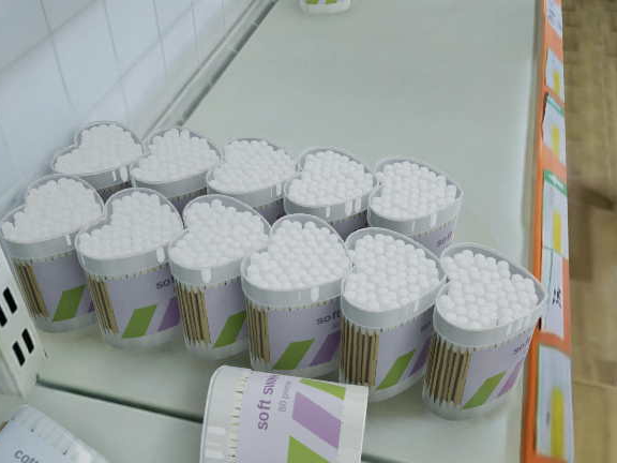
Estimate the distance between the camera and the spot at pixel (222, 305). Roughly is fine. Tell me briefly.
39 cm, roughly.
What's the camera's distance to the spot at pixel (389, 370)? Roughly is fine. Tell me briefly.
Approximately 38 cm.
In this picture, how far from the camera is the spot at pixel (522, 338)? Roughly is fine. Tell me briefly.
36 cm.
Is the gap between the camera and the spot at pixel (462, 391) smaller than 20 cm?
No.
